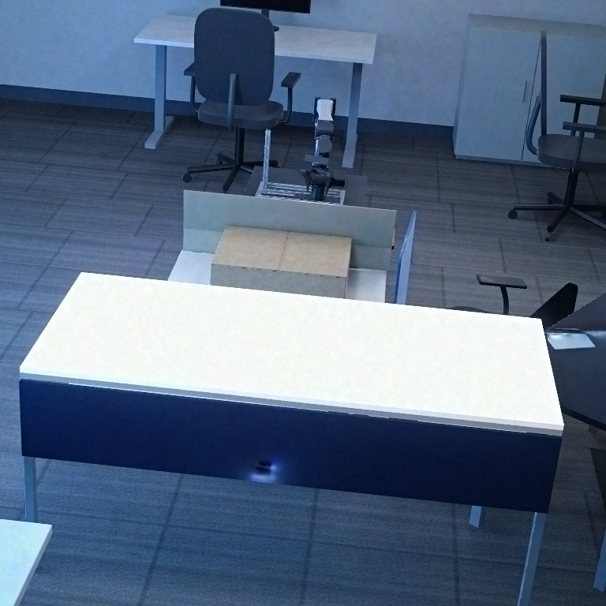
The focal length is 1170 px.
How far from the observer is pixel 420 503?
4.26m

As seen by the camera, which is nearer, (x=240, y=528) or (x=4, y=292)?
(x=240, y=528)

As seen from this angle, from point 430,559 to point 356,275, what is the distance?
1.19 meters

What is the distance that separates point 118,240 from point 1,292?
33.83 inches

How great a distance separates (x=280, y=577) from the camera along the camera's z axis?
3830 millimetres

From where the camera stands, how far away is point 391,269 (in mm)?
6169

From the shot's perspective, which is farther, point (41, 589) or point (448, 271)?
point (448, 271)

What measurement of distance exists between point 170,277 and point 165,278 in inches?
55.31

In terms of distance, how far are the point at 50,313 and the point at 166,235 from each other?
3.656 ft

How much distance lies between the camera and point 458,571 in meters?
3.92

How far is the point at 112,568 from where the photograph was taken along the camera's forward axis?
3813 millimetres

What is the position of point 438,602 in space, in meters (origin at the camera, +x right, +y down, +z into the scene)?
(0.436, 0.966, 3.774)

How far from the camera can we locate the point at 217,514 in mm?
4120

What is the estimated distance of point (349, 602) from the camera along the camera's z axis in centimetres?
374.4

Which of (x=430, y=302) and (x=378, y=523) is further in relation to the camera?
(x=430, y=302)

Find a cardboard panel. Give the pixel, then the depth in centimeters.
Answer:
(376, 222), 455.6 centimeters

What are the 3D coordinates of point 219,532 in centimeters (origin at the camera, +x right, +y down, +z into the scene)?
(-28.6, 78.9, 402.7)

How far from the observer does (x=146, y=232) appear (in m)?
6.39
